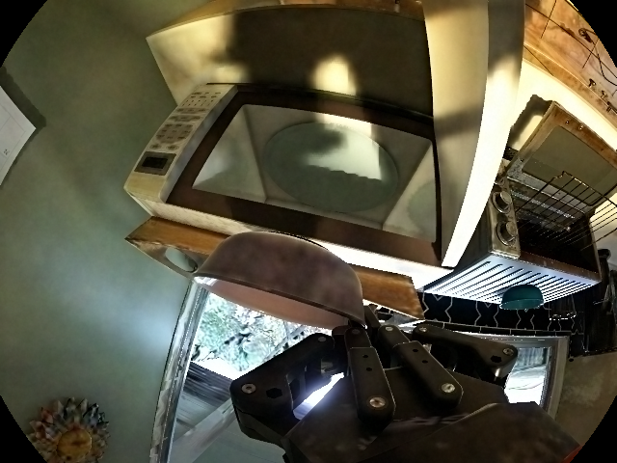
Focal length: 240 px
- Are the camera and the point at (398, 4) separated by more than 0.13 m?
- Yes.
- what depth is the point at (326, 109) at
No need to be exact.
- 0.40 m, roughly.
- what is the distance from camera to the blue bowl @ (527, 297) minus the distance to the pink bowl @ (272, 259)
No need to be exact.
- Depth difference is 0.23 m.
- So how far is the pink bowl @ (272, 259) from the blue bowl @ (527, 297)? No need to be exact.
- Around 0.54 m.
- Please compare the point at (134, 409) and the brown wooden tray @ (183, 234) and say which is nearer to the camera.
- The brown wooden tray @ (183, 234) is closer to the camera.
